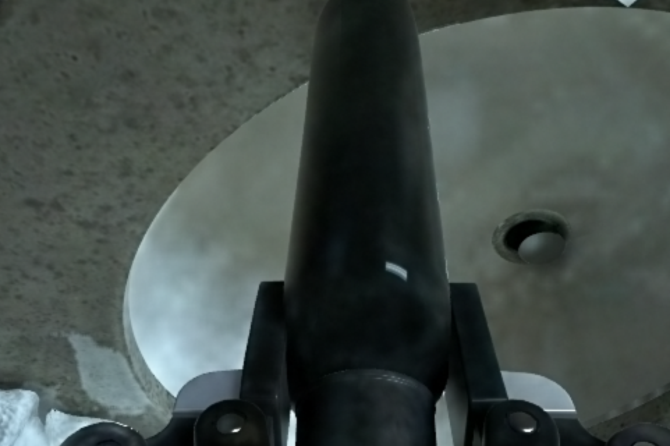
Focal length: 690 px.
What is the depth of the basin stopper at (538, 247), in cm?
54.0
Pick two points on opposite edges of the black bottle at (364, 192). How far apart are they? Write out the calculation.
True size ≈ 3.3 cm
Endpoints: (295, 196), (437, 189)
Size in the image = sqrt((437 - 295)^2 + (196 - 189)^2) = 142 px
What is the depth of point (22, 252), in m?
0.353
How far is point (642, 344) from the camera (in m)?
0.490
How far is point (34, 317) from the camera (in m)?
0.390
